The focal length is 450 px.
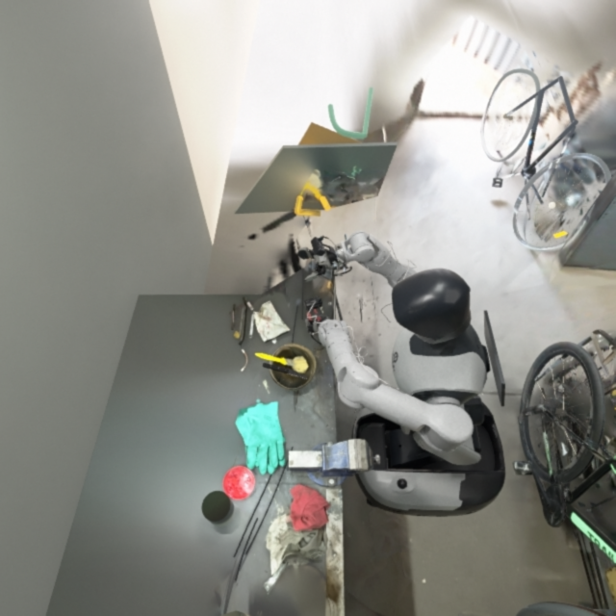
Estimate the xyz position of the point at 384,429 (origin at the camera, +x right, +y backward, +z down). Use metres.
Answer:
(0.406, -2.376, 0.646)

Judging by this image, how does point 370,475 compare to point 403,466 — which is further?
point 403,466

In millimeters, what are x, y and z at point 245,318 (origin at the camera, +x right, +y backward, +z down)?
(-263, -1895, 43)

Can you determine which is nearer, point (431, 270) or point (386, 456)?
point (431, 270)

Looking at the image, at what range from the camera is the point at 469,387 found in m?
1.317

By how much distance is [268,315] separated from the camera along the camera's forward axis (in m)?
1.883

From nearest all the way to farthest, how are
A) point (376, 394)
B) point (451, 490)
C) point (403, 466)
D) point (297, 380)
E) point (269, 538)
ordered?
point (376, 394)
point (269, 538)
point (297, 380)
point (451, 490)
point (403, 466)

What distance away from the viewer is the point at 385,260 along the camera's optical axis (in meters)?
1.701

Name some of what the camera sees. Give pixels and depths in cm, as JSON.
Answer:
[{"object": "green rubber glove", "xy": [257, 425], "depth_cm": 163.6}, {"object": "blue bench vise", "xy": [332, 463], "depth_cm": 146.5}, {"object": "dirty cream rag", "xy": [285, 545], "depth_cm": 139.2}, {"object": "brown basin", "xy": [292, 352], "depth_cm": 178.8}, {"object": "red rag", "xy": [303, 505], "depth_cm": 147.2}, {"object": "dark can", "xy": [219, 508], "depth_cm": 139.3}]

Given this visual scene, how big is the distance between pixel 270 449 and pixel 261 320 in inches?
21.00

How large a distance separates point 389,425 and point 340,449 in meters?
1.017

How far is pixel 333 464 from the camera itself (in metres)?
1.461

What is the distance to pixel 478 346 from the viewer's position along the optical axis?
4.467 ft

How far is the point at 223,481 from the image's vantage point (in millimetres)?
1531

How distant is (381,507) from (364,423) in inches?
16.16

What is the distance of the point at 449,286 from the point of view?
114.0cm

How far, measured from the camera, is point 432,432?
1305 mm

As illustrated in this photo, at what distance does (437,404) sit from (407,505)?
0.993 metres
